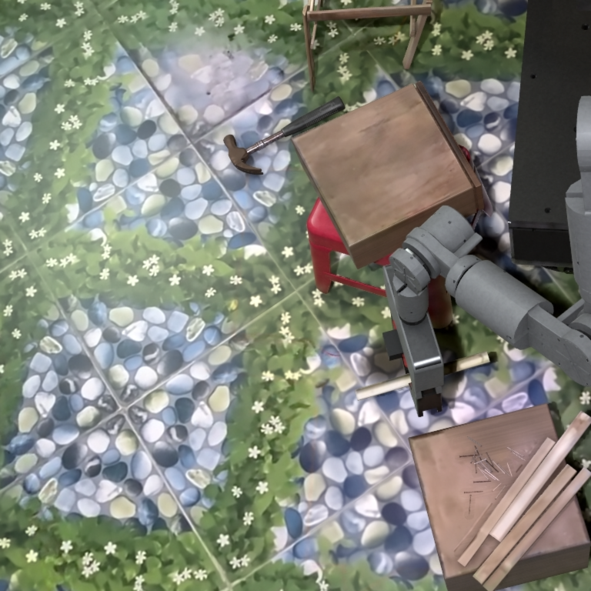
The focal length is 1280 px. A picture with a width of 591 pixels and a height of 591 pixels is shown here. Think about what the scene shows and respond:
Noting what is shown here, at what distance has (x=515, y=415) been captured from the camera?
6.757 feet

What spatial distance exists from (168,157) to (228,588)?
35.00 inches

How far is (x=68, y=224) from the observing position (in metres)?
2.628

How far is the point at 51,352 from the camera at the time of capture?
8.312ft

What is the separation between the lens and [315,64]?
8.693 ft

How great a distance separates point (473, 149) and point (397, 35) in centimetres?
31.0

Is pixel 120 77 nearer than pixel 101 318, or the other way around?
pixel 101 318

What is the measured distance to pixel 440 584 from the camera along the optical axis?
87.97 inches

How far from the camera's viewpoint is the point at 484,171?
2.493 m

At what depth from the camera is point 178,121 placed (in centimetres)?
266.4

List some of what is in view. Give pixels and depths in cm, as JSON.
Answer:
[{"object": "red plastic stool", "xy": [320, 241], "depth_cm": 224.8}, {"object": "brown wooden box", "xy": [388, 144], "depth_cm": 214.5}, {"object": "broad pale stick", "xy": [531, 489], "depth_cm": 200.4}, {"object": "thin tan stick", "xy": [394, 383], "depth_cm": 213.4}]

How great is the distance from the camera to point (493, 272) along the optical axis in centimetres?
164.7

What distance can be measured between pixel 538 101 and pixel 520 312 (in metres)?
0.584

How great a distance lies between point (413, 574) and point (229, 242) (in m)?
0.746

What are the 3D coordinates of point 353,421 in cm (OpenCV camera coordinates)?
(10.7, 23.2, 236.7)

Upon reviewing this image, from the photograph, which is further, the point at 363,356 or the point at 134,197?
the point at 134,197

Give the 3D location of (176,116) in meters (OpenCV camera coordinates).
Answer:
(-0.248, -0.373, 2.669)

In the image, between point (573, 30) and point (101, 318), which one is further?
point (101, 318)
